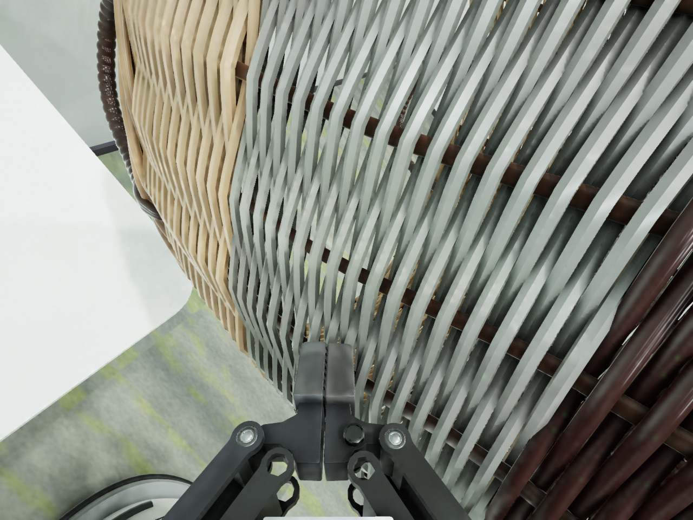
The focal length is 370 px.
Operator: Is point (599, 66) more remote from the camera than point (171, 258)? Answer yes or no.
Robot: No.
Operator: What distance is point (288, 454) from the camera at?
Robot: 8.7cm.
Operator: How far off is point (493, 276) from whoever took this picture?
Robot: 8.1cm.
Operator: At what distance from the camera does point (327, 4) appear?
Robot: 9.4cm.
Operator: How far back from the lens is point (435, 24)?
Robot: 7.9cm.
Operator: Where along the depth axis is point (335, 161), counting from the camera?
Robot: 9.9cm.
